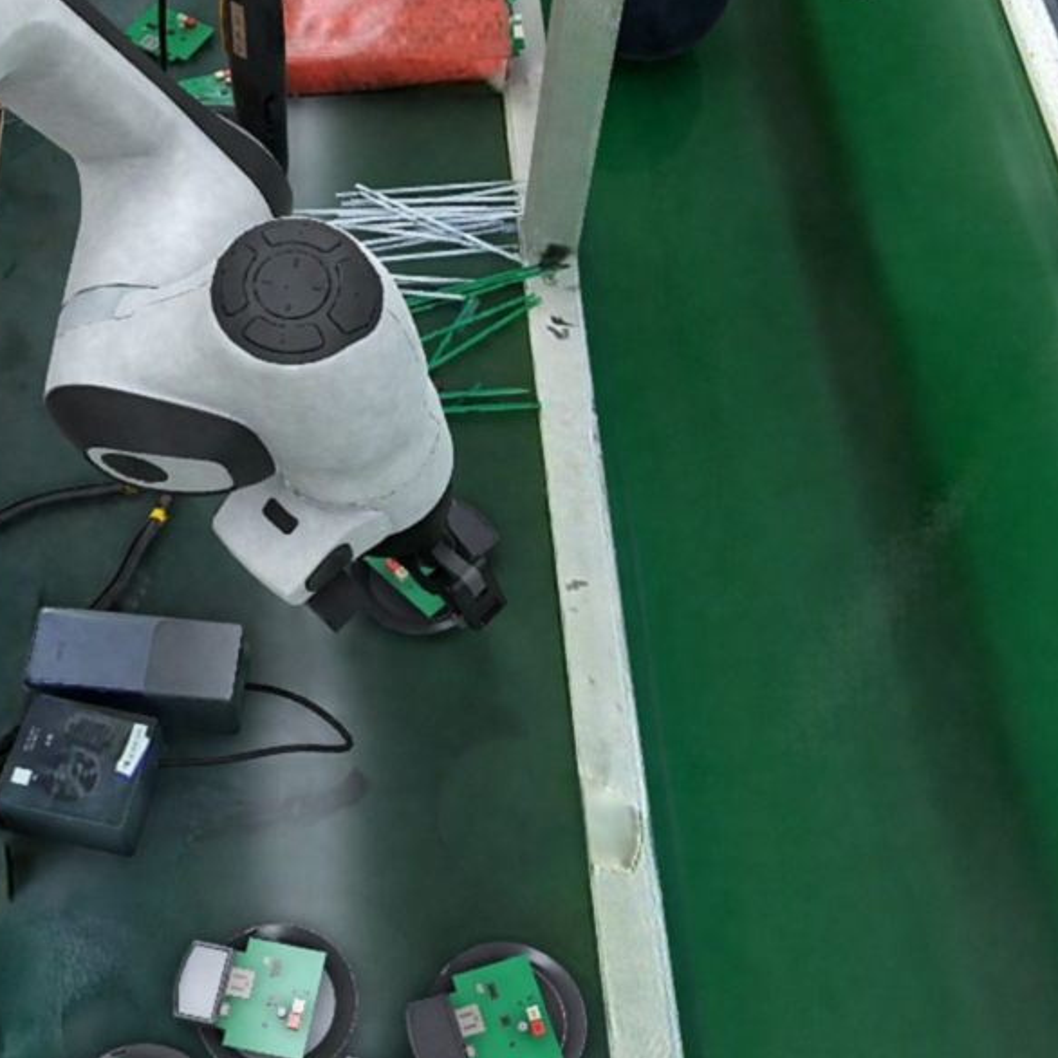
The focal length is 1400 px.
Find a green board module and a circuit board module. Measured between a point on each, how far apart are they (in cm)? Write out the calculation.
Green board module: pixel (286, 1013), depth ≈ 76.0 cm
Circuit board module: pixel (522, 1022), depth ≈ 76.0 cm
Difference across the image ≈ 12.8 cm
Depth difference = 76.0 - 76.0 = 0.0 cm
Total distance = √(difference across the image² + depth difference²) = √(12.8² + 0.0²) = 12.8 cm
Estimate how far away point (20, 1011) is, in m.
0.775
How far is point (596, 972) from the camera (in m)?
0.796
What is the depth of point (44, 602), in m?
0.900
